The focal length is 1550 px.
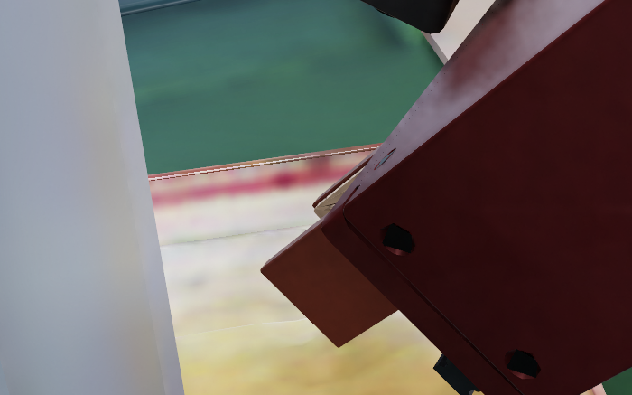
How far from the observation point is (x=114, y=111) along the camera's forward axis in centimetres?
12.9

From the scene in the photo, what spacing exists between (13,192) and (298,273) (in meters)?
0.19

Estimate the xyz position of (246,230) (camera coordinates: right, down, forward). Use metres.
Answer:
(-0.019, 0.009, 0.409)

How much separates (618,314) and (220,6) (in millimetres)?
323

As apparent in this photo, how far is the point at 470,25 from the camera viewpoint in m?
0.48

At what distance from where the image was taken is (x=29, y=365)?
0.468 feet

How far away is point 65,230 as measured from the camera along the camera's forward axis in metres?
0.14

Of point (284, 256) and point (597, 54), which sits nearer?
point (597, 54)

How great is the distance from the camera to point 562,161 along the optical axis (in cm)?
19.8

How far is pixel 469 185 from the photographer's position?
0.681ft

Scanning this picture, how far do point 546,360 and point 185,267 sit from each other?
0.19 metres

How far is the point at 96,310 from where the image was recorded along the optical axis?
14.1 cm

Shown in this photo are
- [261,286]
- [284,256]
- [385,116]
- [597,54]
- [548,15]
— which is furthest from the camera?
[385,116]

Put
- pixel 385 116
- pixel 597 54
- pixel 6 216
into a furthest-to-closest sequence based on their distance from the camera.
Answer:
pixel 385 116 > pixel 597 54 > pixel 6 216

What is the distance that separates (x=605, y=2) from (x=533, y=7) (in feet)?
0.15

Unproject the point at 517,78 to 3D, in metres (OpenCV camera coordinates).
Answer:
(0.025, -0.015, 0.194)

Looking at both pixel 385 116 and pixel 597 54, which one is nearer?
pixel 597 54

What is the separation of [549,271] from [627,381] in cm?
16.1

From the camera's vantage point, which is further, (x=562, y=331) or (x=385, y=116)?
(x=385, y=116)

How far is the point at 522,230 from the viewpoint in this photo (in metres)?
0.21

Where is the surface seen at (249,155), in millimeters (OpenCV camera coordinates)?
(-19, -12, 444)

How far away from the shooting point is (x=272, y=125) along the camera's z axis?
45.6 cm

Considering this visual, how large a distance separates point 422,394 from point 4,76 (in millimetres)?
234
